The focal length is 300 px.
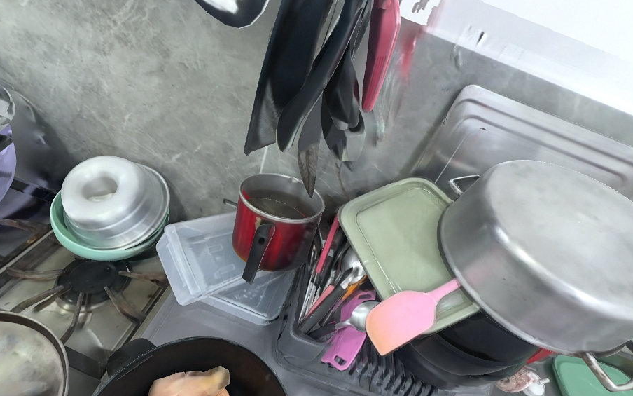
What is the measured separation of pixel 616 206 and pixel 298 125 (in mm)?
366

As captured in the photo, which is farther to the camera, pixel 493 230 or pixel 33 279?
pixel 33 279

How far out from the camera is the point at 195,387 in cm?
35.0

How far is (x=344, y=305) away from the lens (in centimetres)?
46.7

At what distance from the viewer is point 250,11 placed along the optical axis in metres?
0.146

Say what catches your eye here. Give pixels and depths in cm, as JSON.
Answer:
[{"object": "upturned aluminium pot", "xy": [606, 259], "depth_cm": 28.0}, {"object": "stove", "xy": [8, 276], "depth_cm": 48.3}, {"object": "black hanging utensil", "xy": [314, 8], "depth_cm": 16.5}, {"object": "red pot", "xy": [286, 240], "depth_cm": 42.2}, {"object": "aluminium ring mould", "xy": [115, 190], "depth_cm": 51.8}]

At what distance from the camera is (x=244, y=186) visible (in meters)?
0.466

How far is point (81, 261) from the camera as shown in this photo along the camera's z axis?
1.774ft

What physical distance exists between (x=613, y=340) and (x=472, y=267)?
122 millimetres

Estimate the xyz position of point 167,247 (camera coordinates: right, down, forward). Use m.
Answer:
(-0.214, 0.071, 0.414)

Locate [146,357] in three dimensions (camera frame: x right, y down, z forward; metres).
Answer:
(-0.188, 0.176, 0.319)

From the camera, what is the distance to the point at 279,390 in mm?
338

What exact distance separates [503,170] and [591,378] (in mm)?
568

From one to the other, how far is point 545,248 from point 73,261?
2.359 ft

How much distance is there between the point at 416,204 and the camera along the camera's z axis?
0.423 m

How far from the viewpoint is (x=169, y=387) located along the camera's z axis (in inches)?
13.44

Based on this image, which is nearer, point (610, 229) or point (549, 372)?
point (610, 229)

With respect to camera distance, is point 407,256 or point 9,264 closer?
point 407,256
